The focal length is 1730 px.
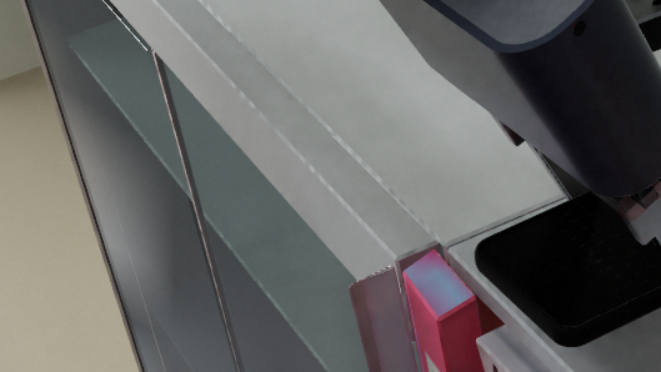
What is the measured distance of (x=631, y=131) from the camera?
59.5 cm

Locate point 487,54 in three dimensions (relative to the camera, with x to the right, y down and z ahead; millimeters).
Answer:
(53, -45, 586)

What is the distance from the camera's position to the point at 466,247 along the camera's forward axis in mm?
825

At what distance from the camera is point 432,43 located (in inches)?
26.22

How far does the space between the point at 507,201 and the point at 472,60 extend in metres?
0.239

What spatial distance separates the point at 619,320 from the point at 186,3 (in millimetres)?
482

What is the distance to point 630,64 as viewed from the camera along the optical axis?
22.91 inches

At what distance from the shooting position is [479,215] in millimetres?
846

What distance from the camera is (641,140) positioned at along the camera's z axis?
1.966 feet

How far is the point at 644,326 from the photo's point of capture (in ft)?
2.468

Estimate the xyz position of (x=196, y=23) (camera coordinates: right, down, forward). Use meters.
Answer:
(-0.081, -0.099, 1.068)

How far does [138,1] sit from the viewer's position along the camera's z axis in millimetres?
1148

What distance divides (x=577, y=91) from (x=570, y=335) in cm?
14.1

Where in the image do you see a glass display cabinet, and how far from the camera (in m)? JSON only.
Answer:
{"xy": [98, 90], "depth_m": 1.404}
